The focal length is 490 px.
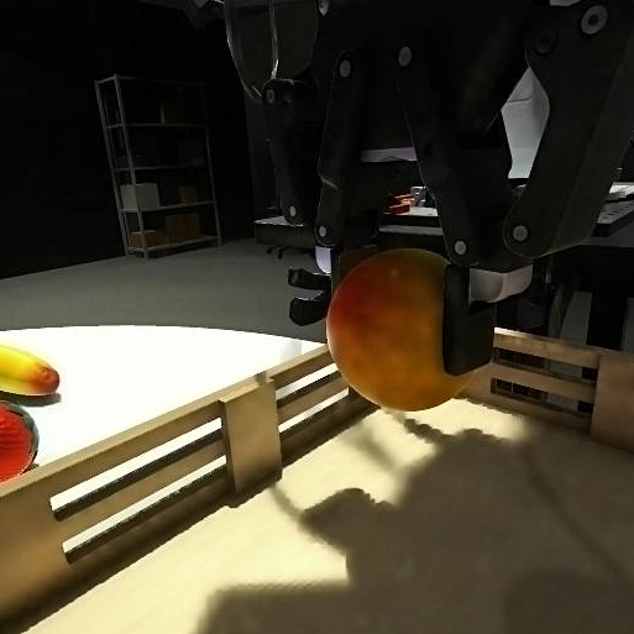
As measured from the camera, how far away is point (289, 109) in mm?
191

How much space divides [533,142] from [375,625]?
0.550 metres

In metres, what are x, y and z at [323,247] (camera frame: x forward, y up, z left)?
(0.201, 0.028, -0.003)

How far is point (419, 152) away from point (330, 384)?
16.3cm

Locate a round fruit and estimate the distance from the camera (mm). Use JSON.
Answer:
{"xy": [403, 309], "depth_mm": 155}

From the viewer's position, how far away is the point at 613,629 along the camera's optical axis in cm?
15.5

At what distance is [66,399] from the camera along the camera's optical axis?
35.7 cm

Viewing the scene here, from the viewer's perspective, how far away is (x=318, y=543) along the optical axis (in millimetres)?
200

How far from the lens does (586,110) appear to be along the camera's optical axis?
11.0 centimetres

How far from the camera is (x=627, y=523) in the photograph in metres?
0.199

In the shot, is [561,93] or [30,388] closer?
[561,93]

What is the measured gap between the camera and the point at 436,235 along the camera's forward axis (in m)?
0.513

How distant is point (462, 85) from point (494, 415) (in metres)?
0.207

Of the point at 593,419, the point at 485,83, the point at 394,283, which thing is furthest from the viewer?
the point at 593,419

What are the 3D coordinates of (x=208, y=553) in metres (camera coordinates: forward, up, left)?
(0.198, -0.096, 0.044)

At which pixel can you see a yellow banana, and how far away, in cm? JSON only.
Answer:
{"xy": [15, 372], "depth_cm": 35.0}

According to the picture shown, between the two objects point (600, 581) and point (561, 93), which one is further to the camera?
point (600, 581)

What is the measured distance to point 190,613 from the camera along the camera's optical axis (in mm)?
171

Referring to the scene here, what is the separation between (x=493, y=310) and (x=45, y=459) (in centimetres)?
26.0
